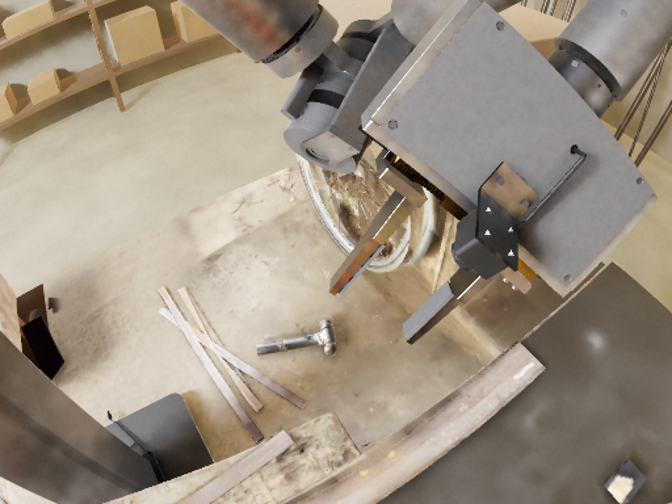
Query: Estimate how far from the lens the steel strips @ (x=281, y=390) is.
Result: Approx. 119.0 cm.
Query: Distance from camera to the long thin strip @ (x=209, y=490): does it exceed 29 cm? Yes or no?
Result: Yes.
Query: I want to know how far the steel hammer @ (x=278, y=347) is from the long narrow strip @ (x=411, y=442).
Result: Approx. 104.8 cm.
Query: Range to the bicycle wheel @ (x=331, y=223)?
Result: Approx. 158.0 cm.
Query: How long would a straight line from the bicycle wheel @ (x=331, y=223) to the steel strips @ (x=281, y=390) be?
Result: Approx. 65.4 cm.
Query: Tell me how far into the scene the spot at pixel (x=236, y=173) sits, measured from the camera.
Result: Approx. 195.2 cm.
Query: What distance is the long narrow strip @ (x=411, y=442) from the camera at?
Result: Approx. 24.6 cm.
